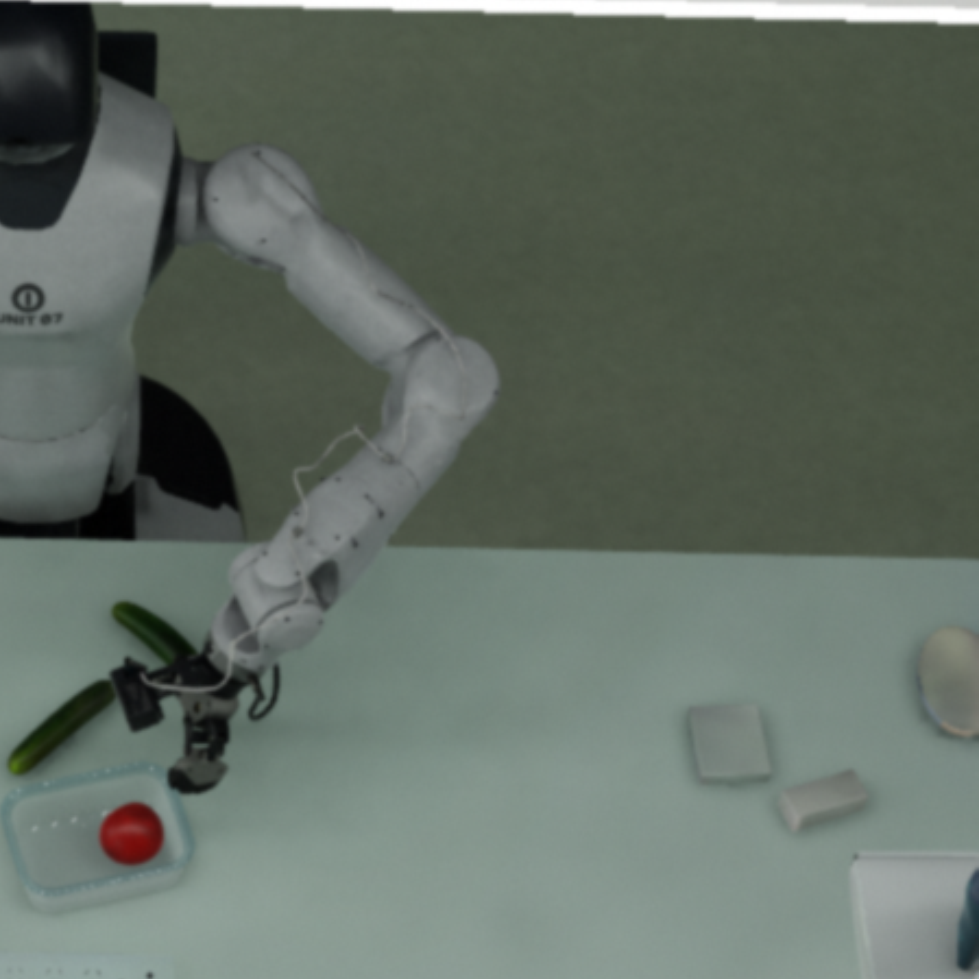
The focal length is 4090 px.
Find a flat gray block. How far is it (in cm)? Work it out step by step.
Location: (720, 755)
Edges: (691, 747), (764, 741)
Apparent size = sqrt((764 - 691)^2 + (747 - 741)^2) = 73 px
True size: about 8.4 cm
Depth = focal length * true size / apparent size = 4090 * 8.4 / 73 = 470.6 cm
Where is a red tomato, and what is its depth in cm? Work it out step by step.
Location: (121, 840)
Edges: (109, 857), (154, 812)
Apparent size = sqrt((154 - 109)^2 + (857 - 812)^2) = 64 px
True size: about 7.0 cm
Depth = focal length * true size / apparent size = 4090 * 7.0 / 64 = 447.3 cm
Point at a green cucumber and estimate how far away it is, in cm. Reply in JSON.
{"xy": [42, 742], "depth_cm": 454.0}
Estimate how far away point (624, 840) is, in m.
4.54
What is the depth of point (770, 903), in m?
4.50
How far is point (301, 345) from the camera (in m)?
5.92
